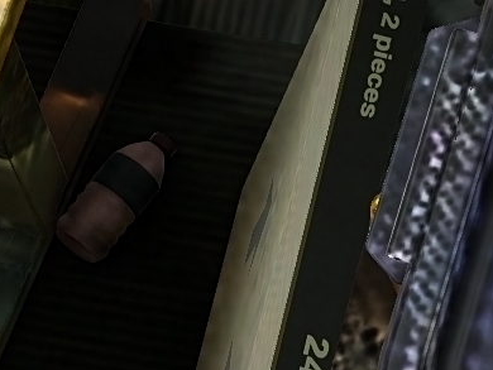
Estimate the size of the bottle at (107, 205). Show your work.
Real size ≈ 14.9 cm
Edges: (70, 251), (165, 135)
Size in pixels = √((165 − 70)² + (251 − 135)²) = 150 px
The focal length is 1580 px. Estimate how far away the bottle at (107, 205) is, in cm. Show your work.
Distance = focal length × real size / size in pixels = 1580 × 14.9 / 150 = 156.9 cm
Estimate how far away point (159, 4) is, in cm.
167.3
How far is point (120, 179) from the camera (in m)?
1.555
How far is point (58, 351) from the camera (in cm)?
156.1
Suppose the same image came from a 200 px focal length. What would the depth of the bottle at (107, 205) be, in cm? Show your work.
Distance = focal length × real size / size in pixels = 200 × 14.9 / 150 = 19.9 cm
